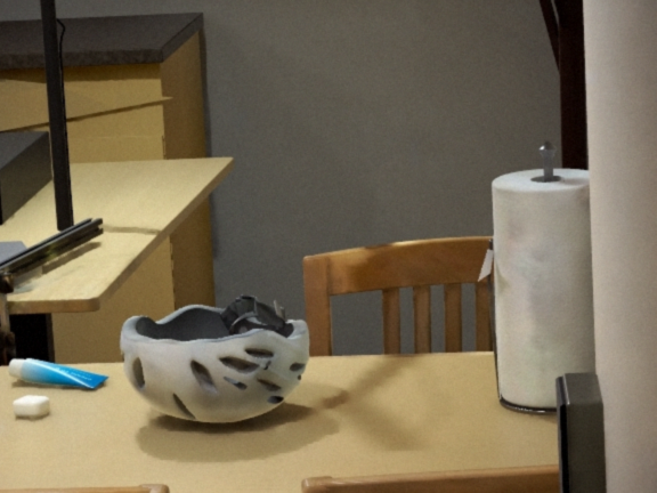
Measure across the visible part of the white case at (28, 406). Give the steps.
Real size ~ 4.8 cm
Endpoints: (12, 406), (49, 406)
Size in the image = 49 - 12 = 37 px
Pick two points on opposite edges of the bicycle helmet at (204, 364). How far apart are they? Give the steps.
Real size ~ 23.1 cm
Endpoints: (126, 379), (309, 345)
Size in the image = sqrt((309 - 126)**2 + (379 - 345)**2) = 186 px
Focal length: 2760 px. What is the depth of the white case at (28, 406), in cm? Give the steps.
Distance = focal length * real size / size in the image = 2760 * 4.8 / 37 = 358.1 cm
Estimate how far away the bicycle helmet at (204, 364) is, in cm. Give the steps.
Distance = focal length * real size / size in the image = 2760 * 23.1 / 186 = 342.8 cm
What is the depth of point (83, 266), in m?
4.144
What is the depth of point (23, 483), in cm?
326.4
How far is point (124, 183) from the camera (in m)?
4.874
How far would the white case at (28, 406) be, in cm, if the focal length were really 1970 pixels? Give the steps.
Distance = focal length * real size / size in the image = 1970 * 4.8 / 37 = 255.6 cm
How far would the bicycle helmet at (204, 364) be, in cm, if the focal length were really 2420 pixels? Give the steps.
Distance = focal length * real size / size in the image = 2420 * 23.1 / 186 = 300.5 cm
